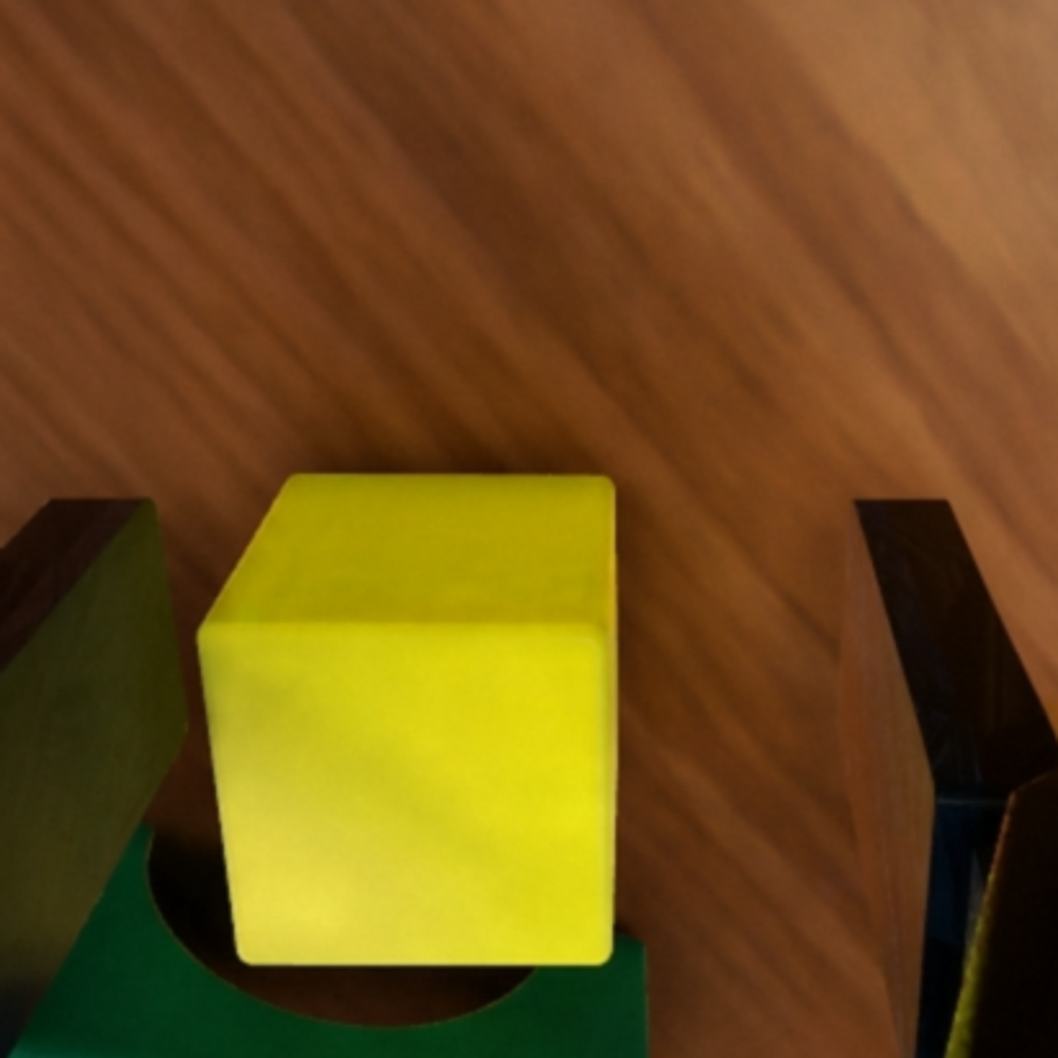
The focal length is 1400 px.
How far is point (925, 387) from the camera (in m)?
0.12
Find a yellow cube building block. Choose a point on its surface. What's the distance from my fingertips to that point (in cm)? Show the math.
Where the fingertips would meet: pixel (515, 591), depth ≈ 11.2 cm
Yellow cube building block: pixel (456, 629), depth ≈ 9.6 cm
Ahead = object depth − fingertip depth = 9.6 − 11.2 = -1.6 cm
Right of the fingertips ≈ -0.2 cm
Down from the fingertips ≈ 0.1 cm
Total distance = √(ahead² + right² + down²) = √((-1.6)² + (-0.2)² + 0.1²) = 1.6 cm
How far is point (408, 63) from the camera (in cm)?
11.2
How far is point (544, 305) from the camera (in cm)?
11.9
